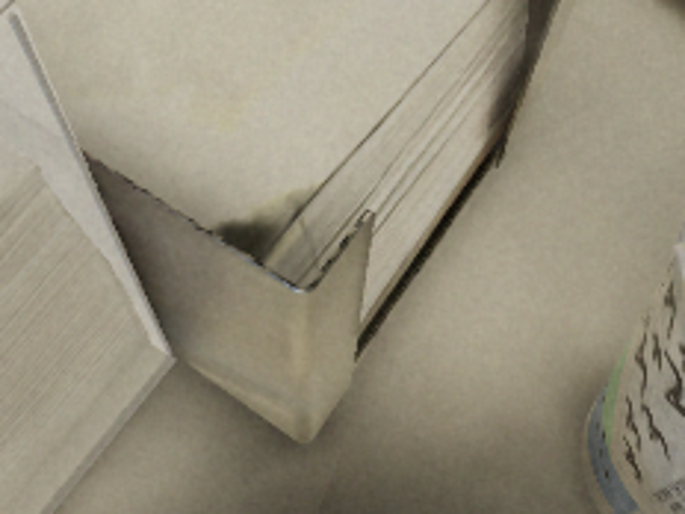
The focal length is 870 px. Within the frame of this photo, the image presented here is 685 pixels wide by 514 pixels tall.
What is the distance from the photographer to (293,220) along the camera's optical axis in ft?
0.633

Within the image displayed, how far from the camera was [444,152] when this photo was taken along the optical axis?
0.837ft

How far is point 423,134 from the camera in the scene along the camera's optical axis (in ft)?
0.769

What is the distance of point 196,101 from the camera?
0.210 metres

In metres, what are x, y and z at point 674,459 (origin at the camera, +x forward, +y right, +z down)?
(0.188, 0.065, 0.040)

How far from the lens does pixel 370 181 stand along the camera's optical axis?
0.718ft

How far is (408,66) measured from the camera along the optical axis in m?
0.212

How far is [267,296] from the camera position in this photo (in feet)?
0.567

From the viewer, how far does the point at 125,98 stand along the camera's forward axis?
21.0cm

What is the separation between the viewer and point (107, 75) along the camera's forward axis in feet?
0.696
